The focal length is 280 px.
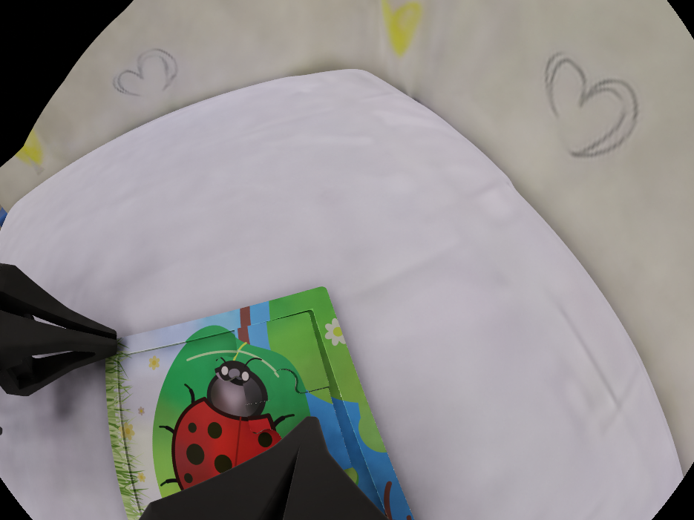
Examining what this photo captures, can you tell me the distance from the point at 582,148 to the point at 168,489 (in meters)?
0.326

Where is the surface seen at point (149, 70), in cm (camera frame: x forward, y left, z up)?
(22.5, 23.6, 22.5)

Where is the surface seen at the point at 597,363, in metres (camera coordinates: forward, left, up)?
(0.129, -0.169, -0.071)

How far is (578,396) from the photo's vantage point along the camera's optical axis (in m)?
0.119

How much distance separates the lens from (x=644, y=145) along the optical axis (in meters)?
0.092

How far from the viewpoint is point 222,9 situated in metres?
0.209

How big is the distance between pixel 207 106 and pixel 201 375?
326mm

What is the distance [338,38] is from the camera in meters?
0.321

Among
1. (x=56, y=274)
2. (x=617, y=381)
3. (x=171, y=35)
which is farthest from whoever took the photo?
(x=171, y=35)

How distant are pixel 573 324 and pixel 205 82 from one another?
18.25 inches

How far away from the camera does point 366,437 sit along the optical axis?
0.112 meters

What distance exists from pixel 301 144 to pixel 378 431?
22.9 cm

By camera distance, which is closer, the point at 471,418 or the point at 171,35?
the point at 471,418

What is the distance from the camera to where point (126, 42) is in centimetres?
17.4

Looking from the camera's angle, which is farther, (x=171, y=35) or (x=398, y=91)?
(x=398, y=91)

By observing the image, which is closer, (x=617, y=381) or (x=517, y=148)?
(x=617, y=381)

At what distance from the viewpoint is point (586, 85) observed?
11.4 centimetres

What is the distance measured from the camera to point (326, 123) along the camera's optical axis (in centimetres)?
26.0

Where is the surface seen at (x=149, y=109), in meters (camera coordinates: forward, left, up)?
(0.272, 0.261, 0.197)

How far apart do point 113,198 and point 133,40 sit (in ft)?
0.601

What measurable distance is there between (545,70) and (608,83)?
0.052 m

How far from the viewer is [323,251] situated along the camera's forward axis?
174 millimetres

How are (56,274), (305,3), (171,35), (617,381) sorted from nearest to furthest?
(617,381) < (56,274) < (171,35) < (305,3)
